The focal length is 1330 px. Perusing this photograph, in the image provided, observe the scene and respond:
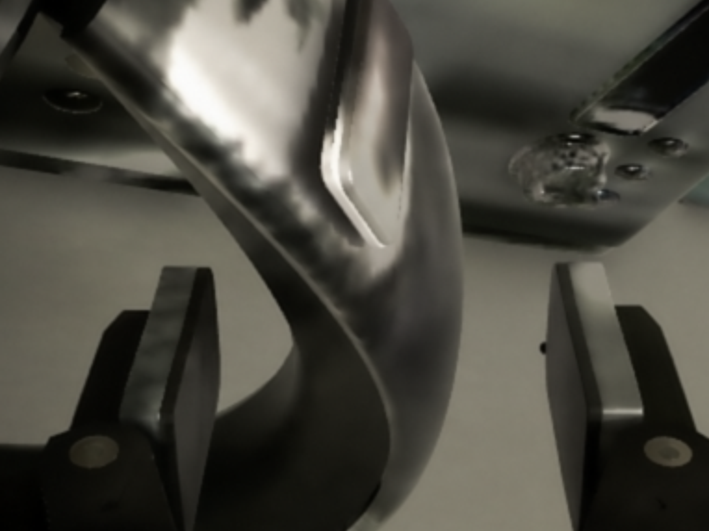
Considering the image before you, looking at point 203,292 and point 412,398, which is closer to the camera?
point 412,398

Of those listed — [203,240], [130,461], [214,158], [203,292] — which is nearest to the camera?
[214,158]

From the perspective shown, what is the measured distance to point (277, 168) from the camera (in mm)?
126

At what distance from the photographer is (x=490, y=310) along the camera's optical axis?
455mm

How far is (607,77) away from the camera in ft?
1.23

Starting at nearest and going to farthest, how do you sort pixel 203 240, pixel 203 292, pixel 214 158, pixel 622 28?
pixel 214 158 → pixel 203 292 → pixel 622 28 → pixel 203 240

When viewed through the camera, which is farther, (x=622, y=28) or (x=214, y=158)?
(x=622, y=28)

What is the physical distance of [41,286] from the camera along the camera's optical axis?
37.5 centimetres

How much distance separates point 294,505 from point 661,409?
0.07 meters

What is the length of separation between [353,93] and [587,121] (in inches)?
10.90

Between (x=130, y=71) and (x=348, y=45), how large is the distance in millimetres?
25

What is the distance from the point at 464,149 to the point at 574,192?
0.121 feet

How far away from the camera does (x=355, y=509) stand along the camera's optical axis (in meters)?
0.20

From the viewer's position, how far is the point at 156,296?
175 mm

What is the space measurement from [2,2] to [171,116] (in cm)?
1.7

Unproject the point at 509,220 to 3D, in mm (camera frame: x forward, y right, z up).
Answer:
(450, 53, 15)

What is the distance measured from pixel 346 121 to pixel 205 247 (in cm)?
28.6

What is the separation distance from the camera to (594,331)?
16.6cm

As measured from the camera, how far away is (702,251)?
526 mm

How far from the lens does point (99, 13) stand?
0.366ft

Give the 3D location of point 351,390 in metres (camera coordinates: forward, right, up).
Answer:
(0.166, 0.000, -0.016)

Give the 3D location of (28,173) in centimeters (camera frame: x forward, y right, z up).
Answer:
(38.8, -9.5, 2.7)

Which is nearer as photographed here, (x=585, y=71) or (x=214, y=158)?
(x=214, y=158)
